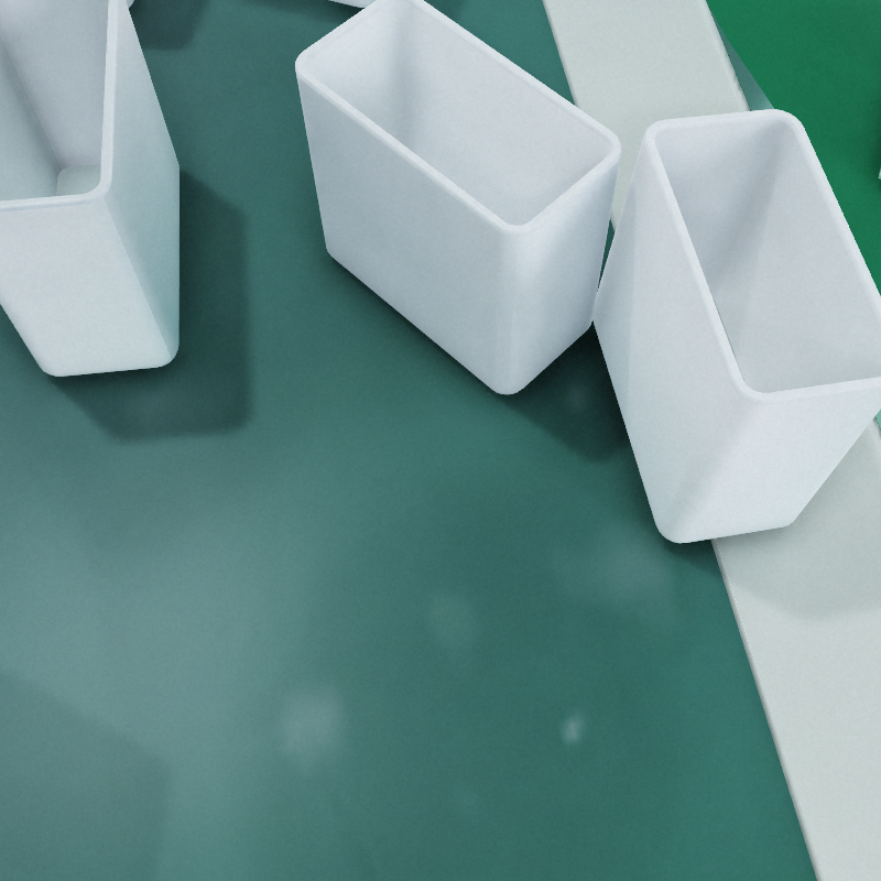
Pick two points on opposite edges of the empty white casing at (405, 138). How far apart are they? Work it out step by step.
Real span ~ 7.4 cm
Endpoints: (301, 52), (595, 296)
Apparent span = sqrt((595 - 301)**2 + (296 - 52)**2) = 382 px
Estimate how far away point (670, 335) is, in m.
0.203
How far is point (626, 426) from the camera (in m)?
0.235
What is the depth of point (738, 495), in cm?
20.8
